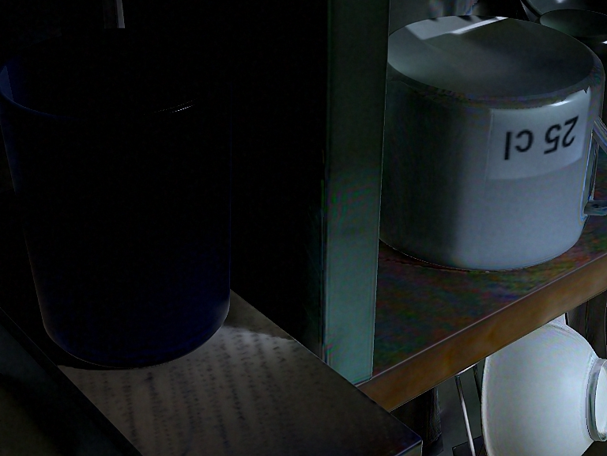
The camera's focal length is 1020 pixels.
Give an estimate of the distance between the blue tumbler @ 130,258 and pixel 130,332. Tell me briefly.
Looks like 2.4 cm.
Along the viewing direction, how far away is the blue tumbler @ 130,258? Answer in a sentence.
That's 25.1 cm.
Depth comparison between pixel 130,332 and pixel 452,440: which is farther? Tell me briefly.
Probably pixel 452,440.
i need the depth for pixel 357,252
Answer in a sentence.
It's roughly 27.2 cm from the lens.
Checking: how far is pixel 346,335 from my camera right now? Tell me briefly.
28.5 cm or so.
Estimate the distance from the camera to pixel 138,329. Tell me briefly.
About 26.4 cm.
